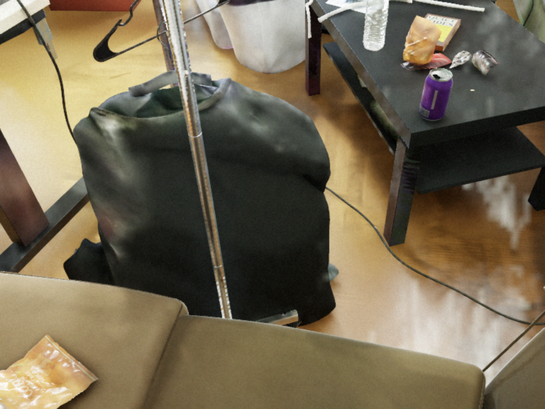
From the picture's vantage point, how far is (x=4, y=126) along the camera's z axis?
85.34 inches

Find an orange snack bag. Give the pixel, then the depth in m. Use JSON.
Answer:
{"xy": [419, 36], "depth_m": 1.459}

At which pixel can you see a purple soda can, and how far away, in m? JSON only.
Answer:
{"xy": [433, 86], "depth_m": 1.256}

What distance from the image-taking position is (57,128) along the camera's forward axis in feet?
6.99

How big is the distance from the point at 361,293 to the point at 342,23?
2.852 ft

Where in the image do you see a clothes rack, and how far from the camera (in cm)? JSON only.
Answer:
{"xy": [177, 44], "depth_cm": 73.9}

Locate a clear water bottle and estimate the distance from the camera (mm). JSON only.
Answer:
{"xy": [375, 18], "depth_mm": 1493}

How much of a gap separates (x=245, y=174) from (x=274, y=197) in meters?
0.08

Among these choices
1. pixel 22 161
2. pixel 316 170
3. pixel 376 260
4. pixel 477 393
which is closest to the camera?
pixel 477 393

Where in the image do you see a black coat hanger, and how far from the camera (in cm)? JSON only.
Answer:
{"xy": [102, 49], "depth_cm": 123.4}

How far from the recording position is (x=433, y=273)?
61.04 inches

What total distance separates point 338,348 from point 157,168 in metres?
0.47

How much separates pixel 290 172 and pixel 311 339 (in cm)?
33.3

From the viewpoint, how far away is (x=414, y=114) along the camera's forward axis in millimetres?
1354

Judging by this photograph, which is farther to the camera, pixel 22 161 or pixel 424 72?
pixel 22 161

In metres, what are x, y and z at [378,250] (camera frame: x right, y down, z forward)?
(0.330, 0.142, 1.618)

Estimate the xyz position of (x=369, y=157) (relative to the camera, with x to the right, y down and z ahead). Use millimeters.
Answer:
(355, -170, 1908)

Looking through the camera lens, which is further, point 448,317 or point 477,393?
point 448,317

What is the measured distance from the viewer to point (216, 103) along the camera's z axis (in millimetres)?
947

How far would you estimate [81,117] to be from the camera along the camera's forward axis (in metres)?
2.17

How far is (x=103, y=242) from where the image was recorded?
1164mm

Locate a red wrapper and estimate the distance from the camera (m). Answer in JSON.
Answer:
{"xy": [435, 61], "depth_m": 1.495}

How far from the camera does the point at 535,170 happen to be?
1818 millimetres
